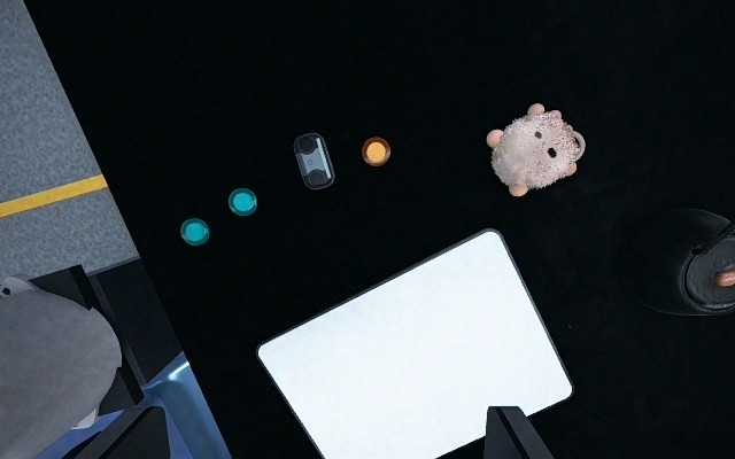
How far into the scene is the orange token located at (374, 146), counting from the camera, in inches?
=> It's roughly 11.8 in from the lens.
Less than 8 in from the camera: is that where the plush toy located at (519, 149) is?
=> No.
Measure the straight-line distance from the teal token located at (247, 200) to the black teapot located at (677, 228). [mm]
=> The distance is about 417 mm.
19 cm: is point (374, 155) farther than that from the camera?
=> Yes.
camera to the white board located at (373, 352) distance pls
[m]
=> Its depth is about 0.337 m.
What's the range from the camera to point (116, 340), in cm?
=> 33.0 cm.
